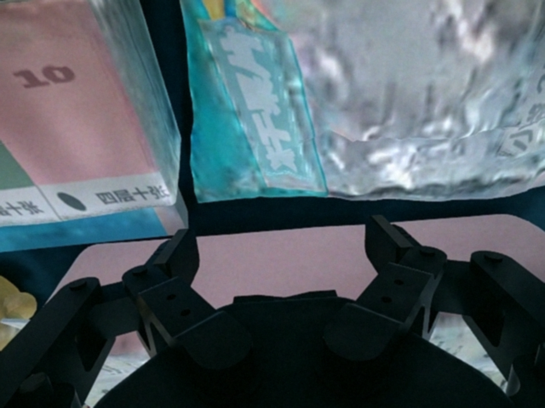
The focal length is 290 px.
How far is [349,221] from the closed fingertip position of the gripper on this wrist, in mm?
68

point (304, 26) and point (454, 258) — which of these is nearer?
point (304, 26)

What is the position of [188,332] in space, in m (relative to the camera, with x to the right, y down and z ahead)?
(-0.018, 0.028, 0.063)

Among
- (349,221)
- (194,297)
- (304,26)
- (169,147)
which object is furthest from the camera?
(349,221)

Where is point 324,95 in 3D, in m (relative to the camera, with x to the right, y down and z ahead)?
(0.020, -0.042, 0.113)

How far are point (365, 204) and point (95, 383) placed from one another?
19.9cm

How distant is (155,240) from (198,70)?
0.121 meters

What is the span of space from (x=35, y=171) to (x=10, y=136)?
0.050 feet

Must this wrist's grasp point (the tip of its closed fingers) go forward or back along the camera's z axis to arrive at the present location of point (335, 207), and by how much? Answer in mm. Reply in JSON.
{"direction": "forward", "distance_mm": 39}

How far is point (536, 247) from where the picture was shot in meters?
0.167

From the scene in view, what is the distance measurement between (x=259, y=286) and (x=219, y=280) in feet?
0.080

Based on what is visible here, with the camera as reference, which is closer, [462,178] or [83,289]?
[83,289]

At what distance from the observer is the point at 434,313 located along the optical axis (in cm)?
10.1

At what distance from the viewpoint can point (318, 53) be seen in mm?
105

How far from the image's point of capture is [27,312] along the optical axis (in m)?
0.205

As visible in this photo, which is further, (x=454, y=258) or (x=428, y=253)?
(x=454, y=258)

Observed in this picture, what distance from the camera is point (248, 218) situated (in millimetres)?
196

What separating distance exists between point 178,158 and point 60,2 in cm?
7.1

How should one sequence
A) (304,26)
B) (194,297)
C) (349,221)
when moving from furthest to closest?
(349,221) → (304,26) → (194,297)

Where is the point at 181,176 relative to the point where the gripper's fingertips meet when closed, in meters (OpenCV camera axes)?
(-0.058, -0.033, 0.019)

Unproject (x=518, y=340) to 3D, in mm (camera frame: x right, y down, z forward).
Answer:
(63, 35, 75)

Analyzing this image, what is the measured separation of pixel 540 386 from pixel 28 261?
0.280 m

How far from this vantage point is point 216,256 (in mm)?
179

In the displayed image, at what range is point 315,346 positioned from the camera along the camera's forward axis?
68 mm

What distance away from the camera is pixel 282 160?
0.147 metres

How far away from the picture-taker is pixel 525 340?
0.073 metres

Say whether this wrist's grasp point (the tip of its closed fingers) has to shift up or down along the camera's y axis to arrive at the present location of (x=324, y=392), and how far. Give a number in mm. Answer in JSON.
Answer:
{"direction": "down", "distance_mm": 20}
